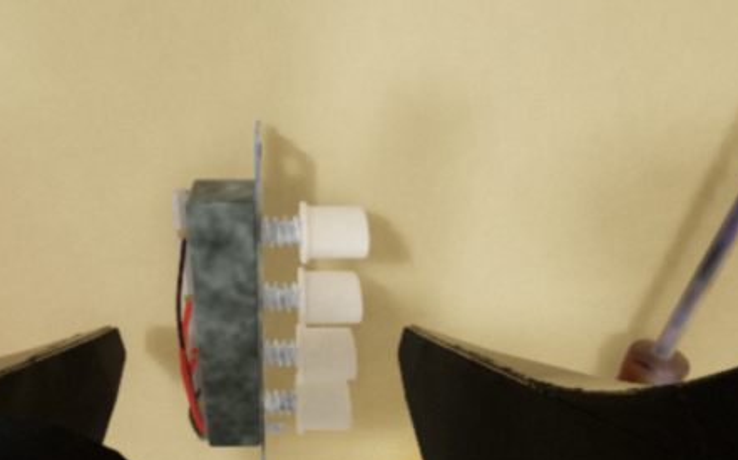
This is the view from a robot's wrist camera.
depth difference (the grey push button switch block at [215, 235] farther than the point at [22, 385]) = 34 millimeters.
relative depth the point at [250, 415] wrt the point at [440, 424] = 26 millimeters.
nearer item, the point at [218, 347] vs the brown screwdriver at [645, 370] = The point at [218, 347].
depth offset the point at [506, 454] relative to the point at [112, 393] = -35 millimeters.
